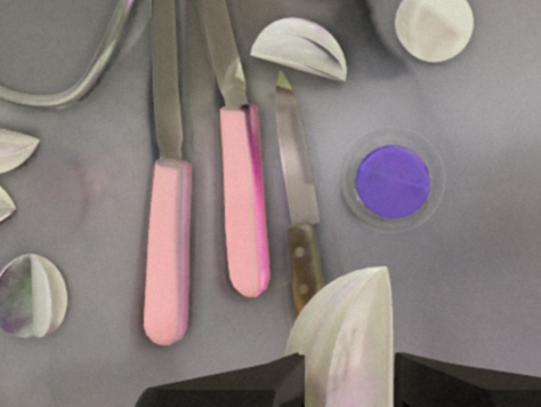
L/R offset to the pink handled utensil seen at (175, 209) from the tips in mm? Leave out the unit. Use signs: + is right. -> -90
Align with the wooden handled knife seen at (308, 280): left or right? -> left
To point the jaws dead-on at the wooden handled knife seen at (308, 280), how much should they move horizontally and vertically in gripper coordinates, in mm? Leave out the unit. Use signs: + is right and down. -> [-12, 43]
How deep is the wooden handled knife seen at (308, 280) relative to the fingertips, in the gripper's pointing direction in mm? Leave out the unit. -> 199
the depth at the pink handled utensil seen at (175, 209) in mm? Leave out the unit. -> 369
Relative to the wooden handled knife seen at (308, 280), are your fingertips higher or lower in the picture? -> lower
